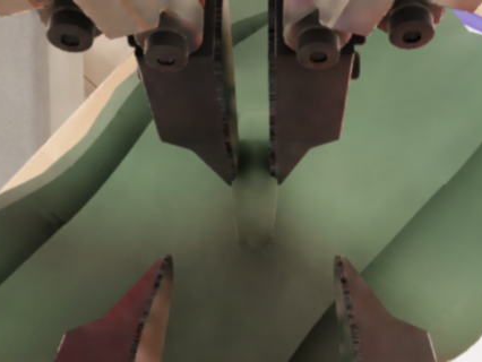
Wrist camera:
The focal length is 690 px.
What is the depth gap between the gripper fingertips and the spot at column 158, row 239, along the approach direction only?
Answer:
About 2.2 cm
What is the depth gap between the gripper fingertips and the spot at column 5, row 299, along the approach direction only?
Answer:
About 0.9 cm
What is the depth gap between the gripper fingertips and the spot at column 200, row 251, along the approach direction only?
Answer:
About 1.3 cm
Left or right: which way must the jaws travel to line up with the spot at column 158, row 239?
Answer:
Left
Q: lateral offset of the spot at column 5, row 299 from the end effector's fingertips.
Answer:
6.1 cm to the left
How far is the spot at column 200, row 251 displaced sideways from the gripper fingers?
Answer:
1.3 cm to the left
